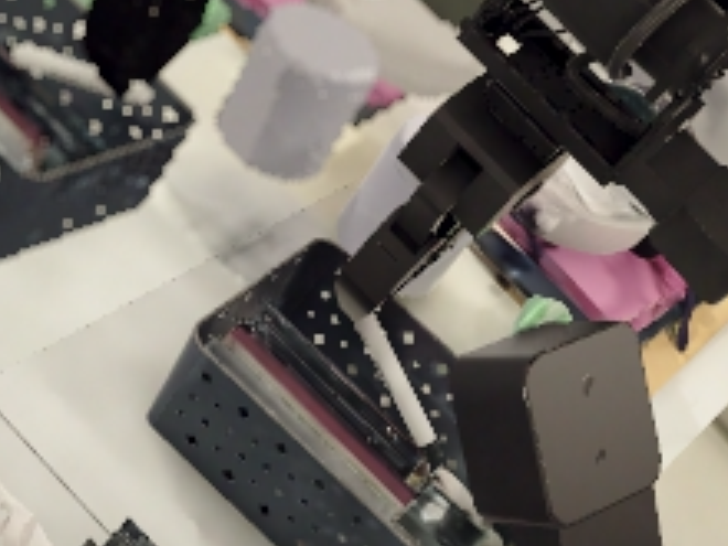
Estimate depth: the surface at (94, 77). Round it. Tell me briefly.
Roughly 29 inches from the viewpoint.
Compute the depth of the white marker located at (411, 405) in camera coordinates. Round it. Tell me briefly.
Maybe 39 inches.
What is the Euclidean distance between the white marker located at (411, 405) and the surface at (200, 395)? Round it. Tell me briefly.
Around 5 inches, point to point.
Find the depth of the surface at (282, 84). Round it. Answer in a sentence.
The depth is 37 inches.
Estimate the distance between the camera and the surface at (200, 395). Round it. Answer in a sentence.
The surface at (200, 395) sits about 36 inches away.
